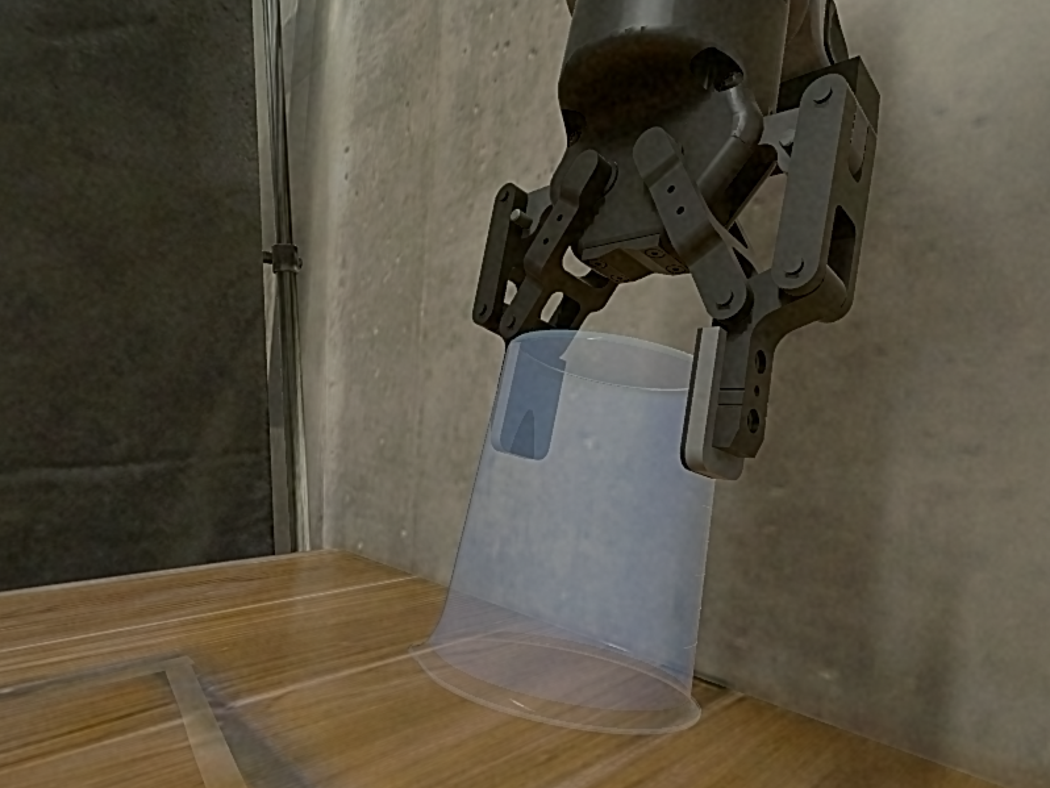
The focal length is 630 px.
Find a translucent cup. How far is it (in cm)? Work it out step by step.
Position in the image: (599, 563)
Edge pixels: (548, 723), (604, 332)
Size in pixels = sqrt((604 - 548)**2 + (723 - 332)**2) = 395 px
Physical size ~ 9.3 cm
Depth = focal length * physical size / size in pixels = 630 * 9.3 / 395 = 14.8 cm
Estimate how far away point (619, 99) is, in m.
0.209
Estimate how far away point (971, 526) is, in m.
0.287
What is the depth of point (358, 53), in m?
0.791
